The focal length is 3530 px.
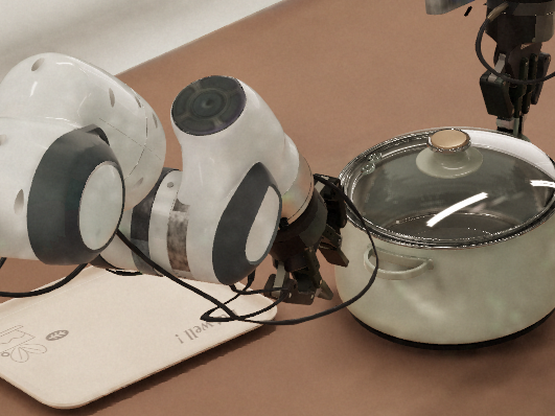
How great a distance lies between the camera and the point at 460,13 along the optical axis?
14.491 ft

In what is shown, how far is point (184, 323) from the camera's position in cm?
373.4

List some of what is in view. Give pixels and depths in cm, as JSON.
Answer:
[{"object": "clear glass pot lid", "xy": [478, 197], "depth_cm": 363.4}, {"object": "light green pot", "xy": [429, 314], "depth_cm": 363.5}]

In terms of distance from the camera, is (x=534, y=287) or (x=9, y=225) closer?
(x=9, y=225)

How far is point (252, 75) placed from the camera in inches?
168.04

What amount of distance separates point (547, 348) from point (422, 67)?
0.69 metres

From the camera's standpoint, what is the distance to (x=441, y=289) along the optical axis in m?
3.62

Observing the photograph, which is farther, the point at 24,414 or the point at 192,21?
the point at 192,21

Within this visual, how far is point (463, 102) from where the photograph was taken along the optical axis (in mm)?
4194

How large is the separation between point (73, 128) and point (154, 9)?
1650mm

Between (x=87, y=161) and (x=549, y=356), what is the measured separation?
102.4 centimetres

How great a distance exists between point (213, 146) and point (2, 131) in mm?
379

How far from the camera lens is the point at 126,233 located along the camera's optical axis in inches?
124.45

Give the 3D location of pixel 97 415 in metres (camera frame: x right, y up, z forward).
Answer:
(-0.182, -0.210, 3.580)

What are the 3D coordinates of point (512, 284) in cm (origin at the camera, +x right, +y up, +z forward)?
(24.2, -7.9, 363.3)

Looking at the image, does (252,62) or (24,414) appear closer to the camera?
(24,414)

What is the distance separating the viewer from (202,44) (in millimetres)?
4342

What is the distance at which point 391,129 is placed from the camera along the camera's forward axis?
413.6 centimetres
